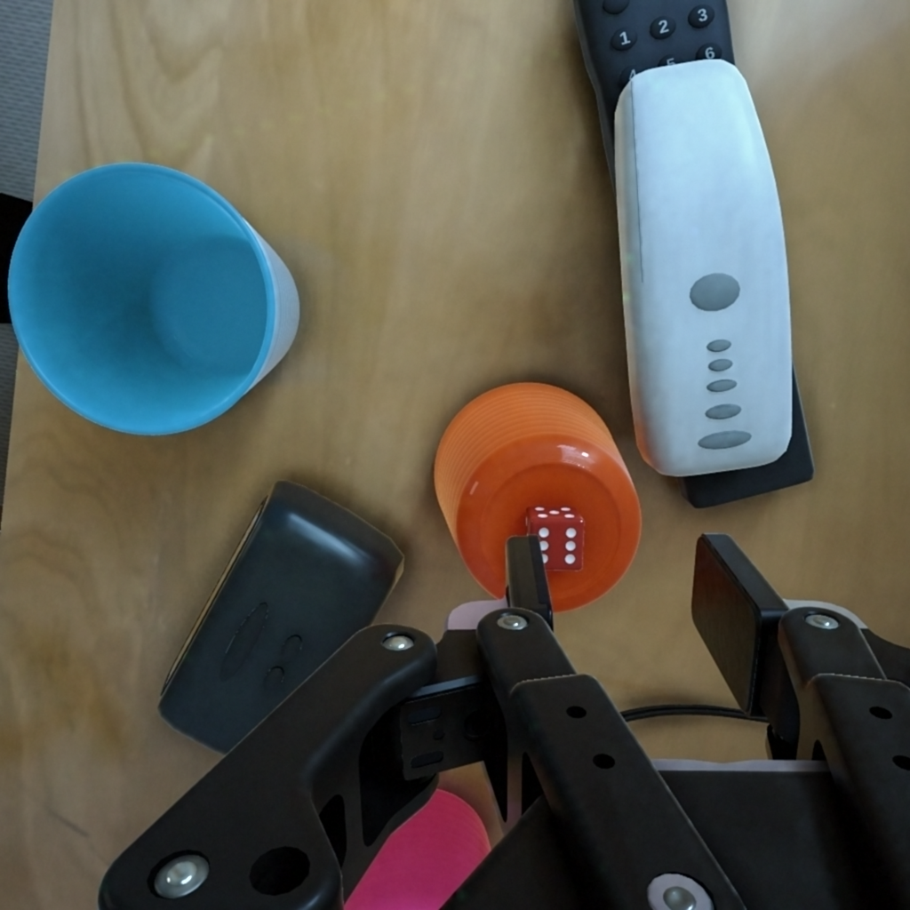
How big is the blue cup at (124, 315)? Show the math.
Real size ≈ 7.6 cm
Edges: (48, 388), (235, 210)
Apparent size = √((235 - 48)² + (388 - 210)²) = 258 px
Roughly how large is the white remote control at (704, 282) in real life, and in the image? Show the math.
Real size ≈ 13.2 cm
Edges: (688, 62), (719, 471)
Apparent size = √((719 - 688)² + (471 - 62)²) = 410 px
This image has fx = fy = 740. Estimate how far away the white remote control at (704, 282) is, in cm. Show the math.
Depth = focal length · real size / apparent size = 740 · 13.2 / 410 = 23.8 cm
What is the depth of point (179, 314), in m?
0.292
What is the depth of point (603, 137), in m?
0.275
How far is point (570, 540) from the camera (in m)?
0.207
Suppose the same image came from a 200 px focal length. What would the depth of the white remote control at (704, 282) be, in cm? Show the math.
Depth = focal length · real size / apparent size = 200 · 13.2 / 410 = 6.4 cm
